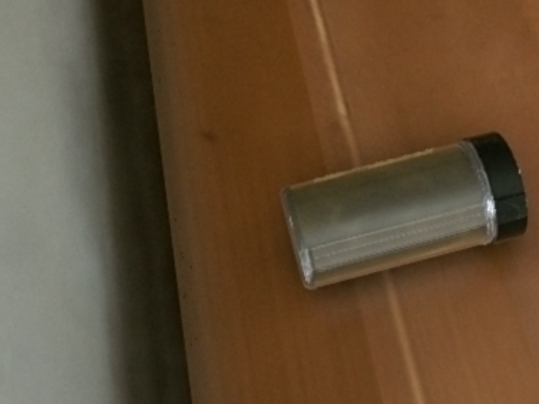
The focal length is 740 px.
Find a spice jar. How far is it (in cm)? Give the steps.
Location: (392, 225)
Endpoints: (291, 239), (490, 188)
Size in pixels = √((490 - 291)² + (239 - 188)²) = 205 px
Actual size ≈ 7.8 cm
Depth = focal length × actual size / size in pixels = 740 × 7.8 / 205 = 28.2 cm
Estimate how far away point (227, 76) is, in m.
0.36
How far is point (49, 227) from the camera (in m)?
0.27
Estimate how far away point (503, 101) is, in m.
0.35
